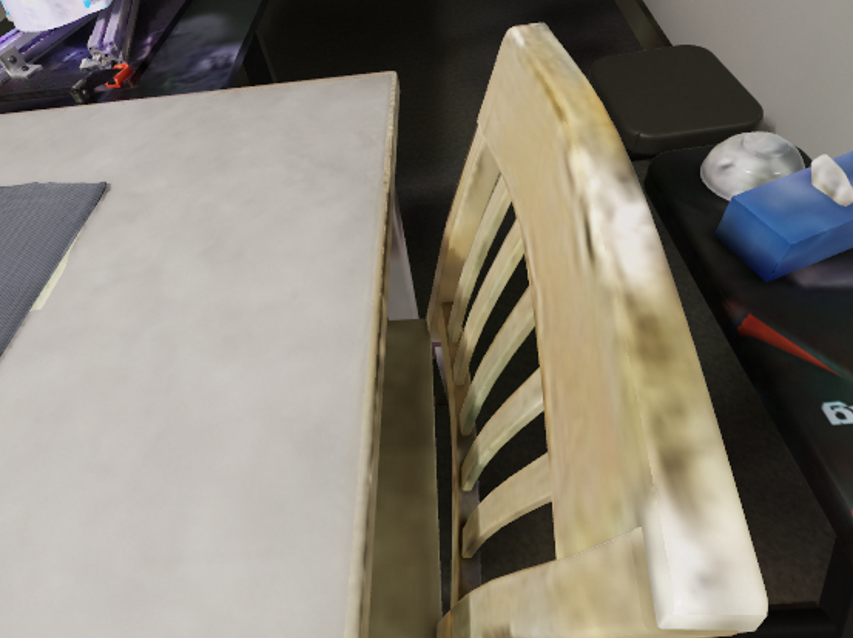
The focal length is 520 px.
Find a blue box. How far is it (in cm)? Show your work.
Position in the image: (750, 228)
Endpoints: (802, 169), (837, 253)
Size in the image = √((837 − 802)² + (253 − 169)²) = 91 px
Physical size ≈ 13.3 cm
Distance from the camera = focal length × physical size ÷ size in the image = 520 × 13.3 ÷ 91 = 76.0 cm
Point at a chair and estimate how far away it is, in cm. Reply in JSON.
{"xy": [665, 450], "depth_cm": 19.9}
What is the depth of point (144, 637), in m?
0.303
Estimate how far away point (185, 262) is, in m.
0.503
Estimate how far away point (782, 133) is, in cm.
120.9
